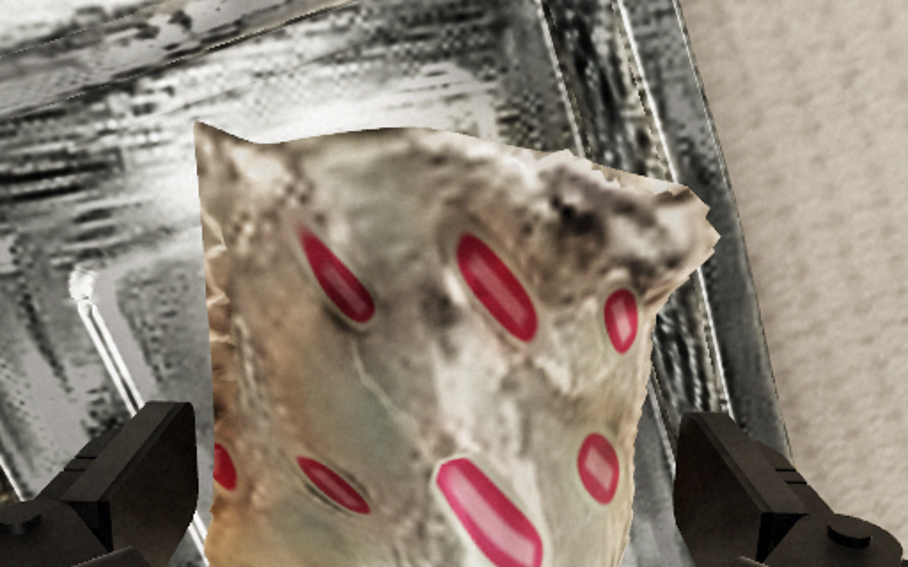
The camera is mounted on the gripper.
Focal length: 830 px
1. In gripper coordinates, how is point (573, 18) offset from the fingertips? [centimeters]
2.8 cm right; 7.7 cm up; 3.6 cm forward.
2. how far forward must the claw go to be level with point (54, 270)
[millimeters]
31 mm.
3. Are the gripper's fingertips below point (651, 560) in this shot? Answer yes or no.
No.
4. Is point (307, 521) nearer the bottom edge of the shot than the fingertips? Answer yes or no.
Yes.
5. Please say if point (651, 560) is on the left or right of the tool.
Right.
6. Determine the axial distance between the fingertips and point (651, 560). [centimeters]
4.4 cm.
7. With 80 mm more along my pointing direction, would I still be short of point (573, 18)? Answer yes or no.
No.
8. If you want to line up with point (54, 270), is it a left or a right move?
Left.
